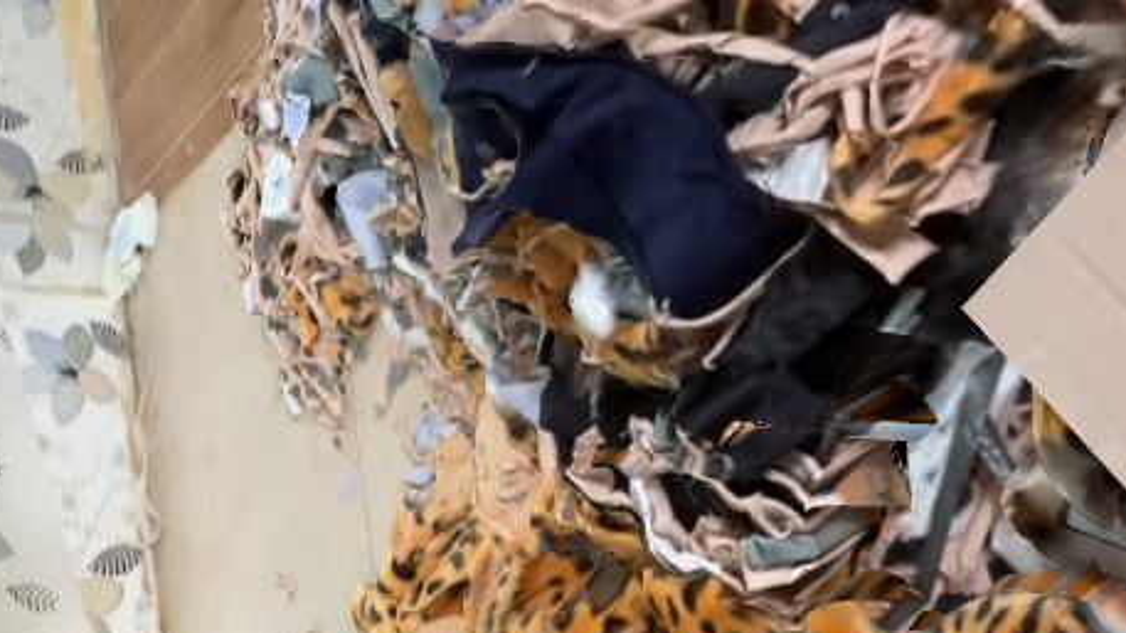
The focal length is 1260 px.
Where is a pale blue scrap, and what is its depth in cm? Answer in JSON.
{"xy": [368, 222], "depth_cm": 79.5}
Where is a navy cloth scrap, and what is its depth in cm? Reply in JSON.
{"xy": [696, 237], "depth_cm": 49.9}
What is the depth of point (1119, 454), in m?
0.392
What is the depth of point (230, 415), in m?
1.056
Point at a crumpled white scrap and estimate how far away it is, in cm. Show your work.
Pixel: (136, 213)
Endpoints: (121, 275), (143, 197)
Size in the image = sqrt((143 - 121)**2 + (275 - 197)**2) = 81 px
Physical size ~ 7.7 cm
Distance from the camera = focal length * physical size / size in the image = 1260 * 7.7 / 81 = 119.8 cm
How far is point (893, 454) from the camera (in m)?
0.560
